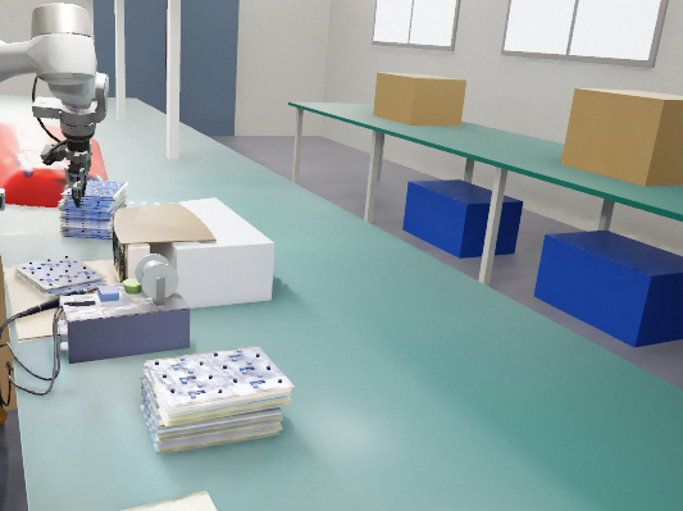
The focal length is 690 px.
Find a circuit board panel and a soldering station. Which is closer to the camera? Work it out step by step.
Circuit board panel: at (230, 382), depth ≈ 89.1 cm
Soldering station: at (133, 311), depth ≈ 110.2 cm
Depths: 89.1 < 110.2
Answer: circuit board panel
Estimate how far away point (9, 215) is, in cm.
185.0
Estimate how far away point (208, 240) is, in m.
1.310
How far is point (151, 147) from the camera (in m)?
3.007
